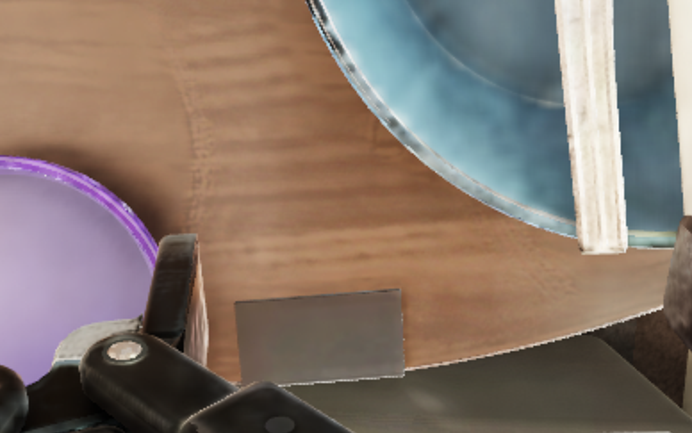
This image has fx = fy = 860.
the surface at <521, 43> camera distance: 24.3 cm
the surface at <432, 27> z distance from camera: 23.9 cm
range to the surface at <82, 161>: 24.1 cm
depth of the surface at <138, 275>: 24.6 cm
